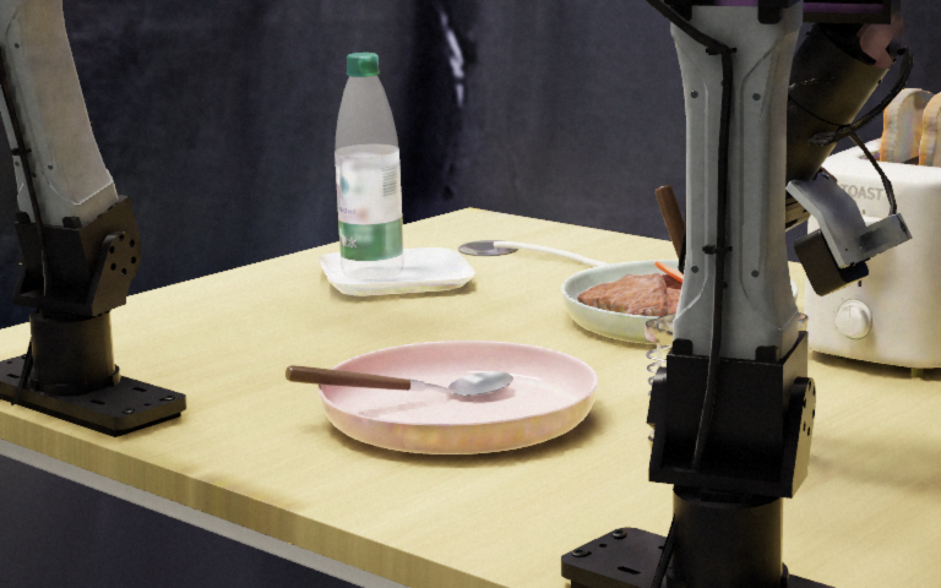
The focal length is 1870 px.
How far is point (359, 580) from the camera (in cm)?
127.7
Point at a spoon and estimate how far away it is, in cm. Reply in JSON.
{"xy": [311, 374], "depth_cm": 140.2}
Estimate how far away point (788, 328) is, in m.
1.03
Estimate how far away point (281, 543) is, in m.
1.33
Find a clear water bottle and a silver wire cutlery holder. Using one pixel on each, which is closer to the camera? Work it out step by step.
Clear water bottle: pixel (364, 161), depth ≈ 179.0 cm
Silver wire cutlery holder: pixel (657, 327), depth ≈ 132.0 cm
Depths: 132.0 < 179.0
Answer: silver wire cutlery holder
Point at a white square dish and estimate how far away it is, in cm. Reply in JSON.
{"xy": [423, 261], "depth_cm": 189.6}
